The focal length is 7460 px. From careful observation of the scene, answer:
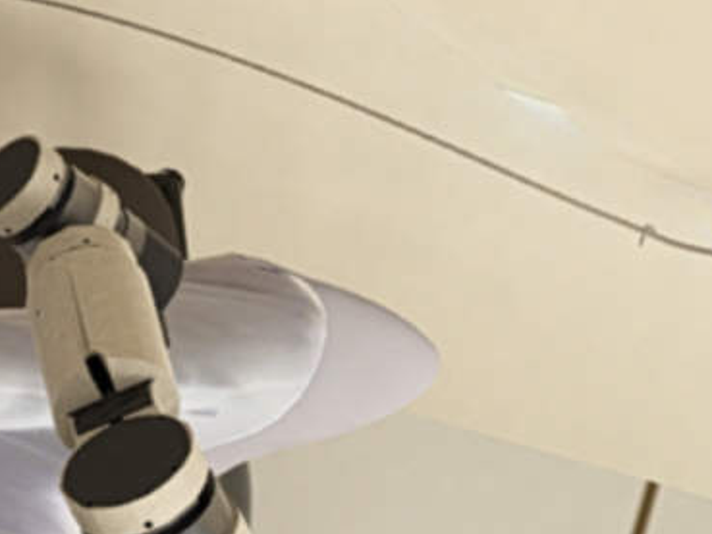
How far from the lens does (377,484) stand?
540.3 centimetres

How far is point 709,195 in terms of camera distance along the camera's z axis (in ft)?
16.477

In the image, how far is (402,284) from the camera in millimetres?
5258

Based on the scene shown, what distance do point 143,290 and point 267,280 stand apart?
0.315 meters

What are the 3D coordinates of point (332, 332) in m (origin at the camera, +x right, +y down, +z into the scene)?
(-0.014, 0.039, 4.405)

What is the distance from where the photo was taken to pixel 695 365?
206.42 inches

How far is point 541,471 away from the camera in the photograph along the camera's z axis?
5418mm

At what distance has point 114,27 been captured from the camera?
504.7cm

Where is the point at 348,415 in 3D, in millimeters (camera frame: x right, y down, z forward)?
(-5, 88, 4421)

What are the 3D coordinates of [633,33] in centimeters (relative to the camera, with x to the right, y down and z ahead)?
(18.1, -15.2, 486.0)

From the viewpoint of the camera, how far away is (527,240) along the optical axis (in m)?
5.149

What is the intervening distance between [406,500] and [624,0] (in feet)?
2.235

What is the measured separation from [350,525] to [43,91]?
440 millimetres

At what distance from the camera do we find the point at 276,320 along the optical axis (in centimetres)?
440.5

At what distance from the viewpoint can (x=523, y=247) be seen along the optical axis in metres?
5.160
